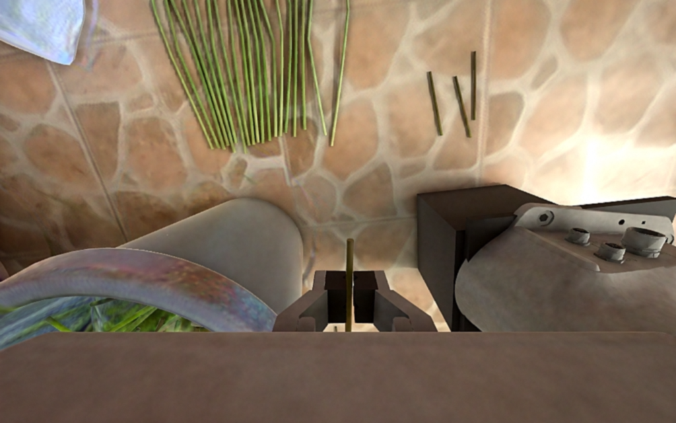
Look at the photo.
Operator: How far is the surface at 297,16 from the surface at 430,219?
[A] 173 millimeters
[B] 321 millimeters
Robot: B
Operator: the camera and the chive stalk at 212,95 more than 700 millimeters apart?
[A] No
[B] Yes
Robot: A
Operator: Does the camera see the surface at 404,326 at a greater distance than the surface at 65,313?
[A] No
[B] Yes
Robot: A
